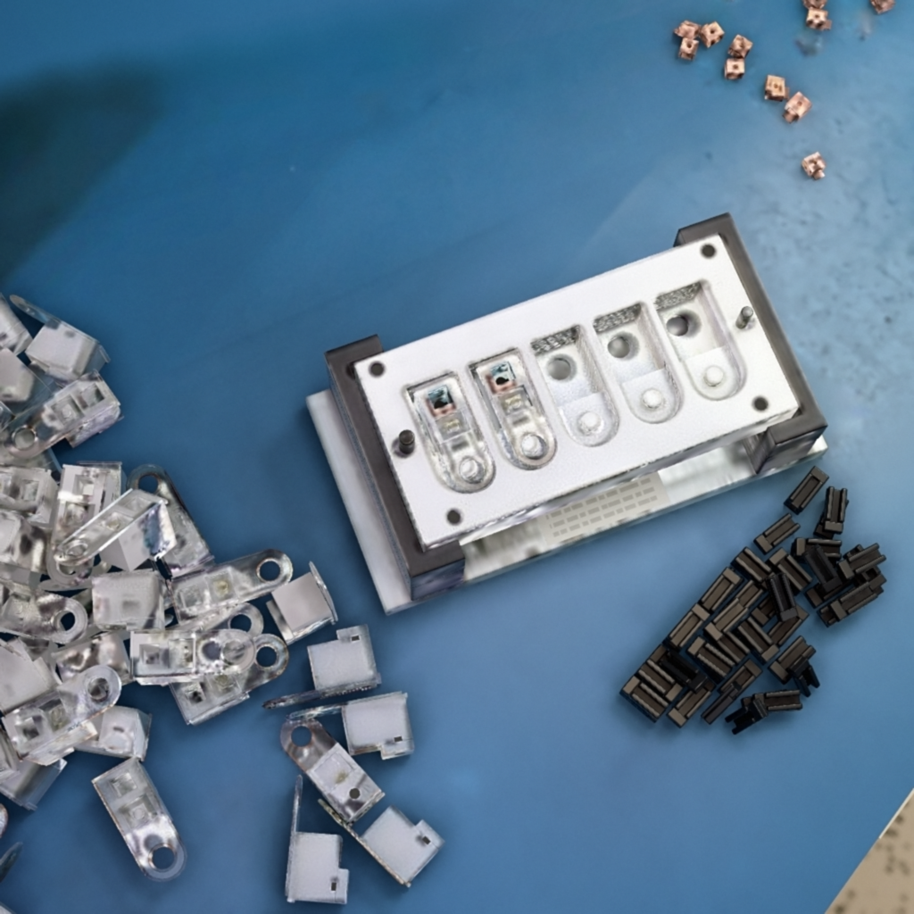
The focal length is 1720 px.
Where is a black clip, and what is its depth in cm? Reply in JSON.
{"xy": [685, 675], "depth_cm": 65.8}
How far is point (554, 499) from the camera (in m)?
0.633
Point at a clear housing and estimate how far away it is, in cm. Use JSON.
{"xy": [149, 668], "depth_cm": 62.7}
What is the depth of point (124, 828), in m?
0.630
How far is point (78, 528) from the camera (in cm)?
64.0
